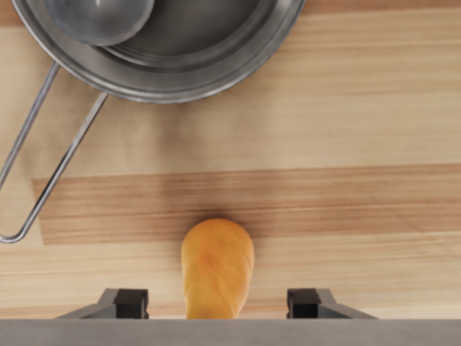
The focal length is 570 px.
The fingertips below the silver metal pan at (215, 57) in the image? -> yes
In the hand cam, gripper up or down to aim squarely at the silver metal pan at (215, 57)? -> up
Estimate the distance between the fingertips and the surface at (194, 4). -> 10.8 cm
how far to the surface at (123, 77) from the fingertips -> 8.7 cm
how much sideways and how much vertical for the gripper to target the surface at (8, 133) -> 8.2 cm left, 6.0 cm up
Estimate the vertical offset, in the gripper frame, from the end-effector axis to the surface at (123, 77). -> 8.1 cm up
